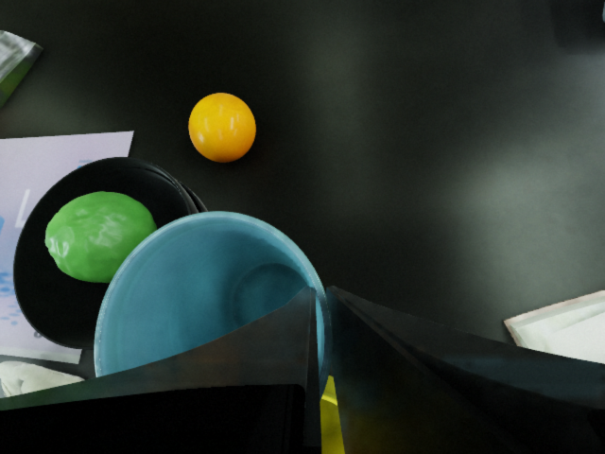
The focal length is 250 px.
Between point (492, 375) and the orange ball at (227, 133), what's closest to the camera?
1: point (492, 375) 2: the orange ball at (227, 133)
1
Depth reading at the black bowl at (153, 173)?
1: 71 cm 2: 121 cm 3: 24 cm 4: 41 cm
3
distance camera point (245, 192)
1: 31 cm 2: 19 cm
1
